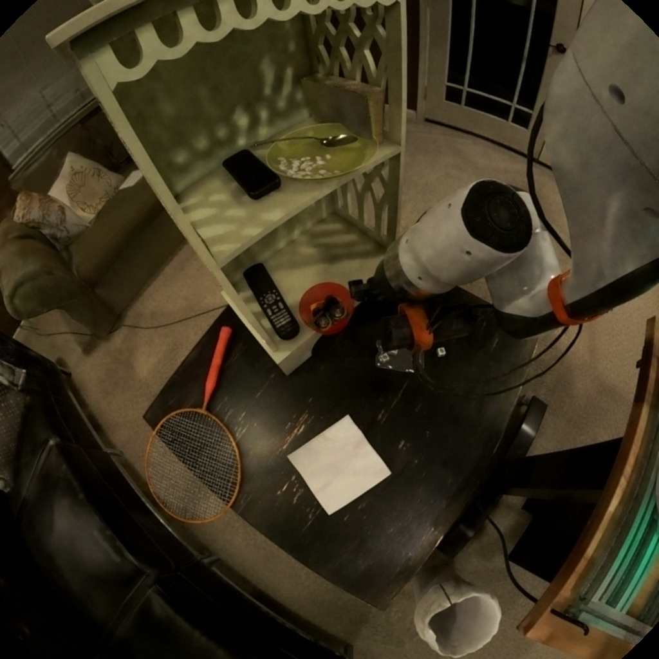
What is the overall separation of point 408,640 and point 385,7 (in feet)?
5.290

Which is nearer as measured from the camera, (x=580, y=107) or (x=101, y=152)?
(x=580, y=107)

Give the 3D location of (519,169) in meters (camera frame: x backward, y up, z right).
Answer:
(-1.523, 1.048, 1.246)

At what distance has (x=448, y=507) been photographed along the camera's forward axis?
1.797 feet

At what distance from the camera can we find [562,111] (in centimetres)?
8.7

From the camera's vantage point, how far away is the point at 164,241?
4.507 feet

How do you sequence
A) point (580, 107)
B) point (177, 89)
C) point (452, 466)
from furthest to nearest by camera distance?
point (452, 466), point (177, 89), point (580, 107)

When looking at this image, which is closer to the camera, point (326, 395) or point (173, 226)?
point (326, 395)

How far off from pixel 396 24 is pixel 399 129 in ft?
0.622

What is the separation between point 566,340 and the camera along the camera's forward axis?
1036mm

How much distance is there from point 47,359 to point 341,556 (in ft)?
5.421

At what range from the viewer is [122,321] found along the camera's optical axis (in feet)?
4.453

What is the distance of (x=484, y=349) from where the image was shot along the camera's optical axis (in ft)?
2.265

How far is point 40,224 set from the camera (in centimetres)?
86.5

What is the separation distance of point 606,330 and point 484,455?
1099mm

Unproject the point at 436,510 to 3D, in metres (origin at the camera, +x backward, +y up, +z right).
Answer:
(-0.550, -0.392, 0.232)

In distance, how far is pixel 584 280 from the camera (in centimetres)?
15.1
